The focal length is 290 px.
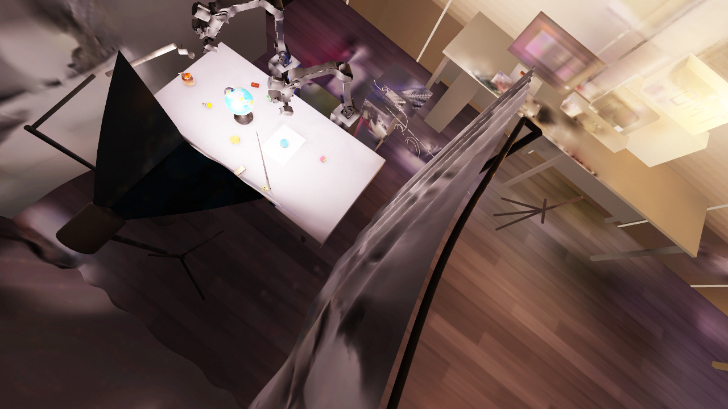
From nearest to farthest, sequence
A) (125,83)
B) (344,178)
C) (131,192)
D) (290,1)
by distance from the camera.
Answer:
(125,83) < (131,192) < (344,178) < (290,1)

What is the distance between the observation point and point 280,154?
1625 millimetres

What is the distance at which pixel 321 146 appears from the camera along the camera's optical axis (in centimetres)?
169.5

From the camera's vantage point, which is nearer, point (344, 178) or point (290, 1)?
point (344, 178)

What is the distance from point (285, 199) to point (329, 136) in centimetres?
46.9

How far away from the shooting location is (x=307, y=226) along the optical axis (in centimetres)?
154.7

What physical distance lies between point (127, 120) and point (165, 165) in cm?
32.2

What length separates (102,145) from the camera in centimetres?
92.8

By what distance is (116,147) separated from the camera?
38.81 inches

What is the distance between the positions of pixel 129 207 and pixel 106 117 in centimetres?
35.0

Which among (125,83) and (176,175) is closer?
(125,83)

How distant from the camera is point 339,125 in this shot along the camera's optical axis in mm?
1826

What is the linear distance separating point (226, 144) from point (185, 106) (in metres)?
0.305

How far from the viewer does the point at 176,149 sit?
134.4cm

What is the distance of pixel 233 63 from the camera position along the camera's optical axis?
1.712 meters

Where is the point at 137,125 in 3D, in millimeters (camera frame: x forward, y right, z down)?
(1038, -810, -284)

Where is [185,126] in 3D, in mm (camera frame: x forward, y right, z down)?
(1543, -953, -414)
